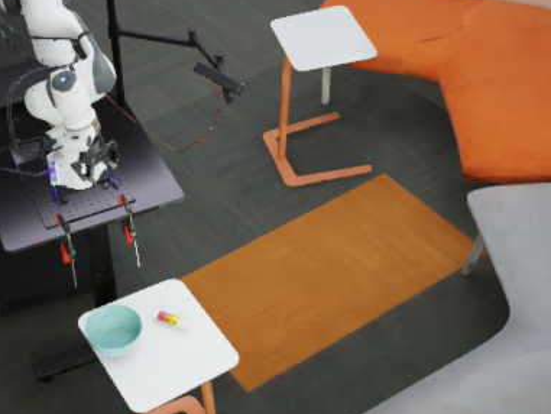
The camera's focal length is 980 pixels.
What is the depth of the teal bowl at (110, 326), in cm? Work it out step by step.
Real size ≈ 17.1 cm
Opposite edges: (83, 330), (141, 330)
Size in pixels = 141 − 83 = 58 px
Distance from the camera = focal length × real size / size in pixels = 980 × 17.1 / 58 = 288.9 cm
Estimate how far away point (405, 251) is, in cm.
400.4
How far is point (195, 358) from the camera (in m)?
2.86
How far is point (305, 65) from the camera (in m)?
3.96
